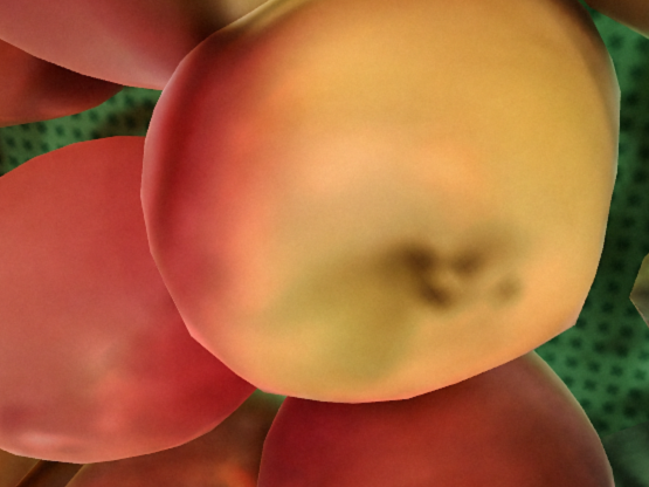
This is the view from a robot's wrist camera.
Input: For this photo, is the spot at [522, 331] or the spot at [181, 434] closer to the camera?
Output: The spot at [522, 331]
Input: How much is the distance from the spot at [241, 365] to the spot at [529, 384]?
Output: 0.054 m
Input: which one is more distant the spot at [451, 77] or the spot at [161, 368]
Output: The spot at [161, 368]
